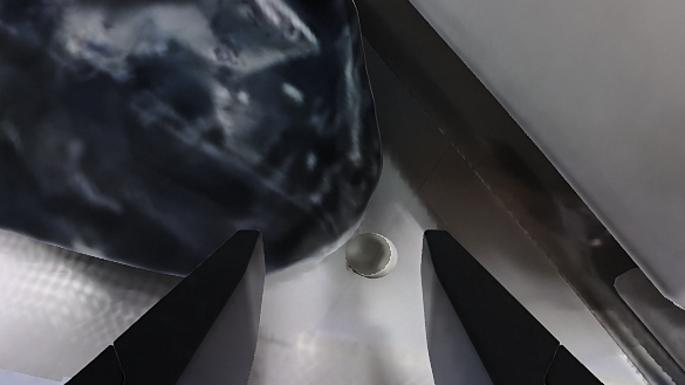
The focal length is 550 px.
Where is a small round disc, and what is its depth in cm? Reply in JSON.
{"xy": [376, 258], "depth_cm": 15.9}
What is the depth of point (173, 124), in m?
0.140
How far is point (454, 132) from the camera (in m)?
0.185
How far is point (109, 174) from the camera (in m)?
0.134
